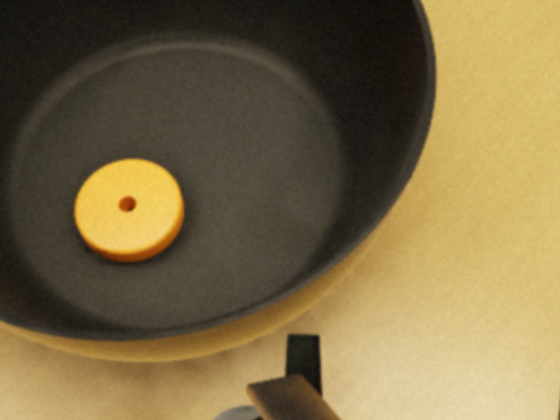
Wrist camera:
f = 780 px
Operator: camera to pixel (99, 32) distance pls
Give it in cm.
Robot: 30.8 centimeters
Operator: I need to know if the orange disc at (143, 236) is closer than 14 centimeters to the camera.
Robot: No
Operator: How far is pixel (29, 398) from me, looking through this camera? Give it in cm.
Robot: 25.4 centimeters
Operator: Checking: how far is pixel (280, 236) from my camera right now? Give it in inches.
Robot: 10.8 inches
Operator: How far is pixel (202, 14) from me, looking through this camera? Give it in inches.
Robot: 12.2 inches
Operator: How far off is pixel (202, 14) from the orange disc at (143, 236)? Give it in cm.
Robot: 9.8 centimeters
